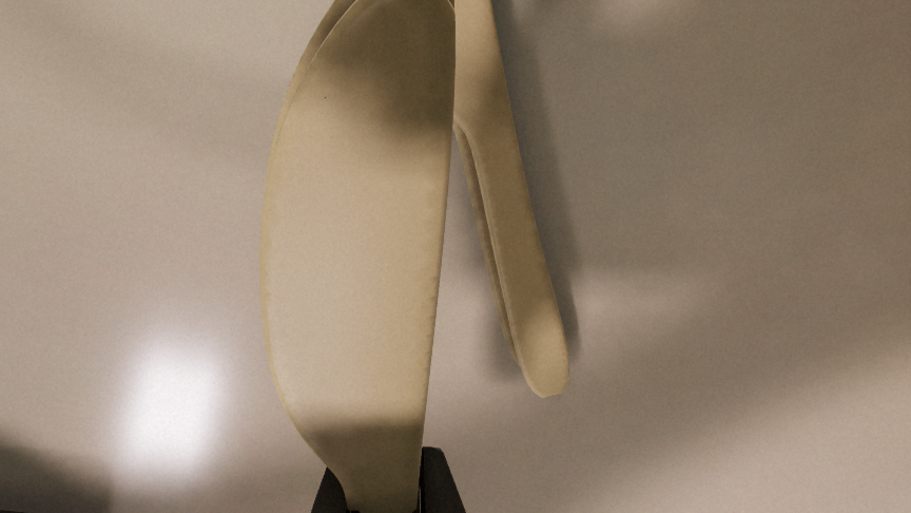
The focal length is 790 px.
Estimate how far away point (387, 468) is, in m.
0.097
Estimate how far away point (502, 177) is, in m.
0.170
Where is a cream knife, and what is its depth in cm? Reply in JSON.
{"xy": [400, 69], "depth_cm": 5.6}
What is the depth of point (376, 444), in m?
0.094
